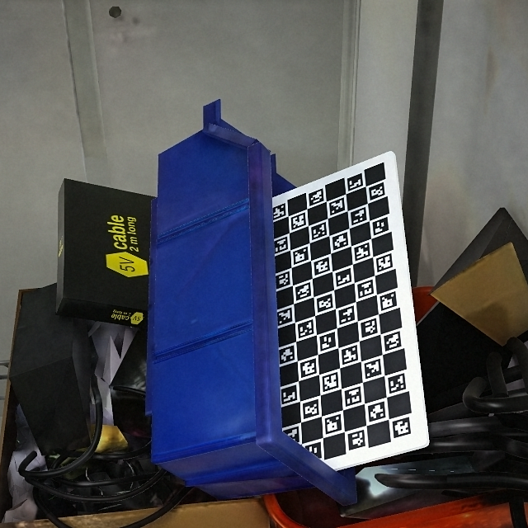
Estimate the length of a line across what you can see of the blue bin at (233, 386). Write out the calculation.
Physical span ~ 33.6 cm
Edge pixels: (185, 139), (259, 494)
Span in the image = sqrt((259 - 185)**2 + (494 - 139)**2) = 363 px
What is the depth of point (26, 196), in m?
1.954
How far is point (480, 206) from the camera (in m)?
1.195
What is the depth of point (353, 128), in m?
1.882
